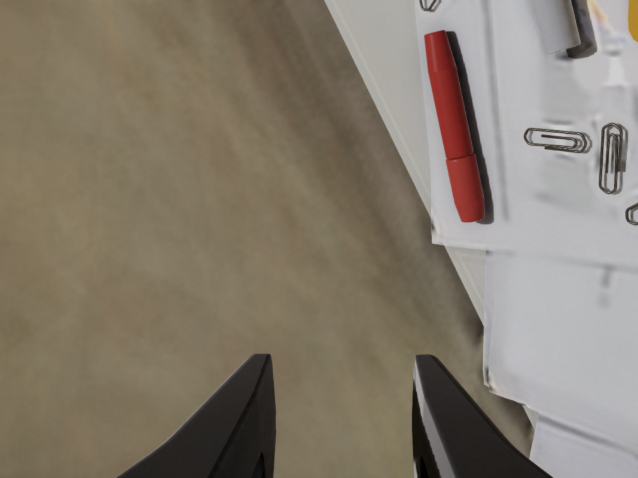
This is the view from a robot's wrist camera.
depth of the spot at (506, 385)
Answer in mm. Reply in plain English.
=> I'd estimate 308 mm.
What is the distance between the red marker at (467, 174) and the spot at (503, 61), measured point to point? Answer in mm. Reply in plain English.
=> Around 41 mm.
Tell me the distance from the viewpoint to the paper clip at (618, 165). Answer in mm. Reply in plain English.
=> Looks like 247 mm.
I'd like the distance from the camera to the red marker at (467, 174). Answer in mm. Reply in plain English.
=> The red marker at (467, 174) sits about 283 mm away.
